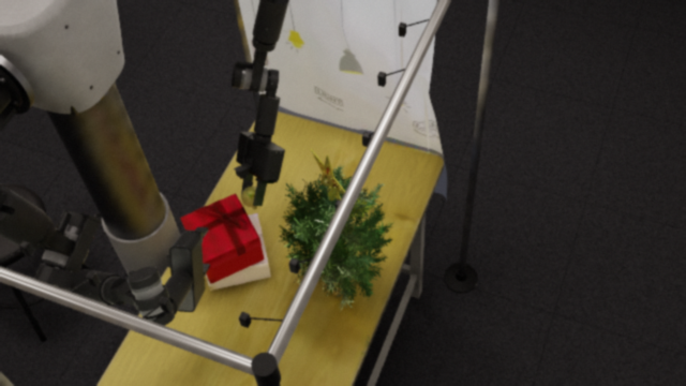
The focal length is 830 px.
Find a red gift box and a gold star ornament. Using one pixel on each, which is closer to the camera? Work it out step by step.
Red gift box: at (218, 276), depth ≈ 204.7 cm
Gold star ornament: at (328, 174), depth ≈ 175.0 cm
Compare the depths: 175.0 < 204.7
Closer to the camera: gold star ornament
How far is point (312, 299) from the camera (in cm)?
210.7
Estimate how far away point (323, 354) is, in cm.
201.8
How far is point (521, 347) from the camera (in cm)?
279.3
